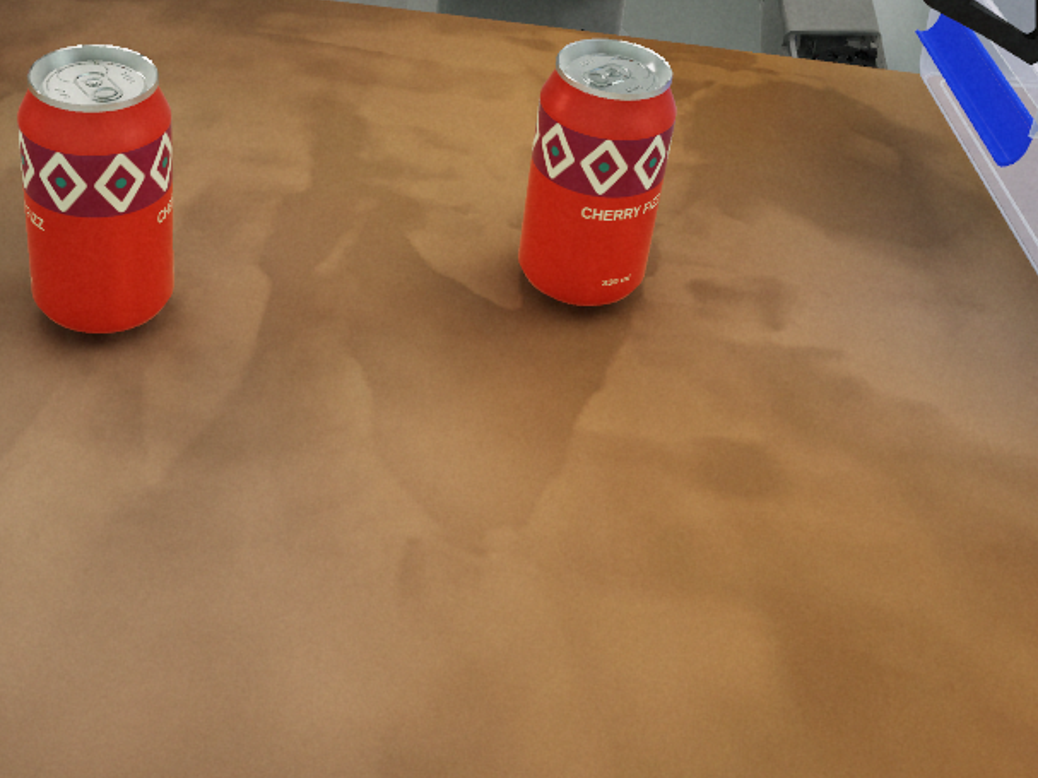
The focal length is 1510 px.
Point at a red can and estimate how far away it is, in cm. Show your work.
Location: (606, 153)
Opposite edges: (568, 304), (621, 41)
Span in the image = sqrt((621 - 568)^2 + (304 - 41)^2) = 268 px
Real span: about 13.0 cm
Depth = focal length * real span / span in the image = 1510 * 13.0 / 268 = 73.2 cm
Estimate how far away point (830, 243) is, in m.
0.820
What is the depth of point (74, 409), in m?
0.649
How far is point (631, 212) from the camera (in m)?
0.713
